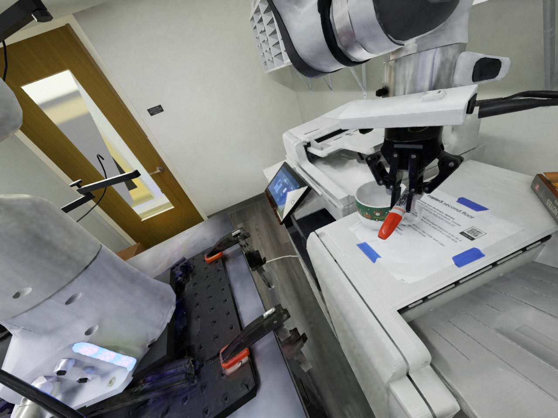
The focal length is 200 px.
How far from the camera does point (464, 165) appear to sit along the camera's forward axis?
0.609 meters

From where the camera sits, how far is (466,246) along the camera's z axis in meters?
0.416

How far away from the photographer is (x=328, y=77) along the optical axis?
4.917 ft

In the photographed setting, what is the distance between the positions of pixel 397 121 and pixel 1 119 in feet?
1.413

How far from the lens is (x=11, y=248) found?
183 millimetres

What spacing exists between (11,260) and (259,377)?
288 millimetres

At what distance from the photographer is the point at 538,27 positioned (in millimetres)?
515

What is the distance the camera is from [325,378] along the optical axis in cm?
109.4

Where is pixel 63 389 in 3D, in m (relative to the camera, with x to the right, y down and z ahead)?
(-0.277, 0.231, 0.255)

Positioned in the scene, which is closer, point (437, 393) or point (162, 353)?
point (162, 353)

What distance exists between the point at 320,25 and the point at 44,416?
0.532 m

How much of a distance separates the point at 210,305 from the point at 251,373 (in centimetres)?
13.5

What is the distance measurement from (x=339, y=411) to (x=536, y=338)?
1.026m

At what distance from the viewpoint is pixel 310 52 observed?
0.250 metres

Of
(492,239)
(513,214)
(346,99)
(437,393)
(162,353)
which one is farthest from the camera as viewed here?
(346,99)

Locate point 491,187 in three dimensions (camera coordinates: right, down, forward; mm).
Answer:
(548, -54, 512)

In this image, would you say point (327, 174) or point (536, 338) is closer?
point (536, 338)

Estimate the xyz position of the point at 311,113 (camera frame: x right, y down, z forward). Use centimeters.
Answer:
(34.3, -99.2, 207.2)

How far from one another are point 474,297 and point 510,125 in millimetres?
609

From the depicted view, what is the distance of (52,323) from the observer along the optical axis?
0.216 metres

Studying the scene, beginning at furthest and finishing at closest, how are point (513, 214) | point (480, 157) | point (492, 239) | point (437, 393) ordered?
point (480, 157), point (513, 214), point (492, 239), point (437, 393)

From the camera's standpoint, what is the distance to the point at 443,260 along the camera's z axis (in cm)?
40.9

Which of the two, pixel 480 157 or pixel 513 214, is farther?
pixel 480 157
